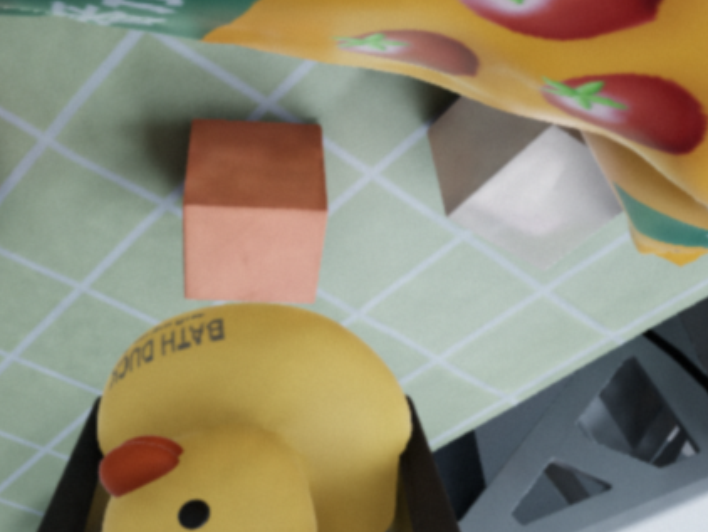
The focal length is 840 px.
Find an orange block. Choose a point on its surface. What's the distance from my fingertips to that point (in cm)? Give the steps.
Where the fingertips would meet: at (259, 417), depth ≈ 13.3 cm
Orange block: at (232, 172), depth ≈ 21.0 cm
Forward = object depth − fingertip depth = 21.0 − 13.3 = 7.7 cm
Right of the fingertips ≈ -0.9 cm
Down from the fingertips ≈ -4.2 cm
Straight-line distance = √(forward² + right² + down²) = √(7.7² + (-0.9)² + (-4.2)²) = 8.8 cm
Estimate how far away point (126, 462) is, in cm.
9.8
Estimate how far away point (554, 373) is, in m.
0.309
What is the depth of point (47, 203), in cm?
24.6
